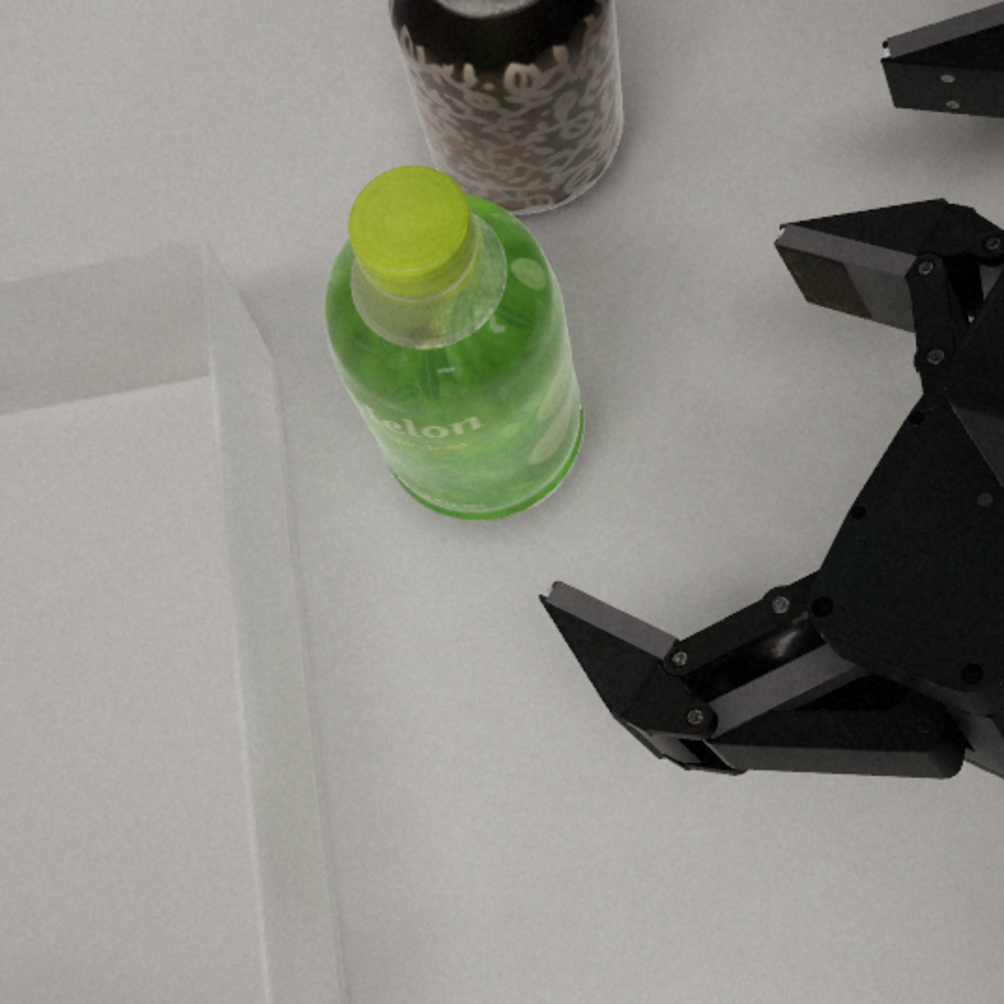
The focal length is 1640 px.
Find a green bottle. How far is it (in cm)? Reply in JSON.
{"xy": [494, 425], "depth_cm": 44.0}
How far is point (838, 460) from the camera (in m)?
0.508
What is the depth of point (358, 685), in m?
0.517
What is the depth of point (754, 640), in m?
0.361
